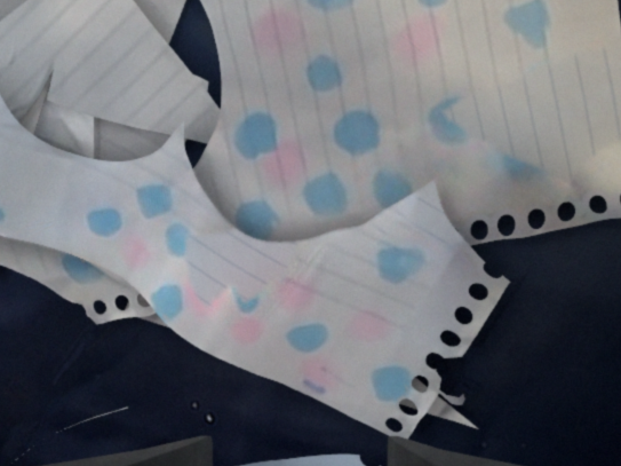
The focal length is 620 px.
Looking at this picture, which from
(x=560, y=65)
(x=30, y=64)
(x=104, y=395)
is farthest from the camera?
(x=104, y=395)

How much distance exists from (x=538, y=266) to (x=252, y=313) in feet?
0.290

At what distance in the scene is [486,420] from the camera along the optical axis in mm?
197

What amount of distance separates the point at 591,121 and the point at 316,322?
3.92 inches

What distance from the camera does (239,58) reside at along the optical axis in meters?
0.189

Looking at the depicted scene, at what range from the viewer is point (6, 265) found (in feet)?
0.674

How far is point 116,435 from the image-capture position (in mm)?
219

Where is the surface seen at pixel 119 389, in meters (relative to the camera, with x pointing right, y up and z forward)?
(-0.066, -0.054, 0.216)

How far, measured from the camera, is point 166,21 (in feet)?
0.640

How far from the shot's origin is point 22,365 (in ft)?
0.725

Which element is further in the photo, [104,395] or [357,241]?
[104,395]

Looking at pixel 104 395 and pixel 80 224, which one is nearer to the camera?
pixel 80 224

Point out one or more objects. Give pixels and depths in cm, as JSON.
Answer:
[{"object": "spotted white paper sheet", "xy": [426, 64], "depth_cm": 18.4}, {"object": "pointed paper offcut", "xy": [443, 410], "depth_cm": 19.6}]

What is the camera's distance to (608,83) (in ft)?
0.560

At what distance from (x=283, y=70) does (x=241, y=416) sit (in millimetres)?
114

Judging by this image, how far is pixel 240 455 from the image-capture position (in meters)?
0.212

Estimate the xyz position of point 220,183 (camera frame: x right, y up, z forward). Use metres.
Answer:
(-0.028, 0.015, 0.193)

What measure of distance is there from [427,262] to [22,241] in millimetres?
130
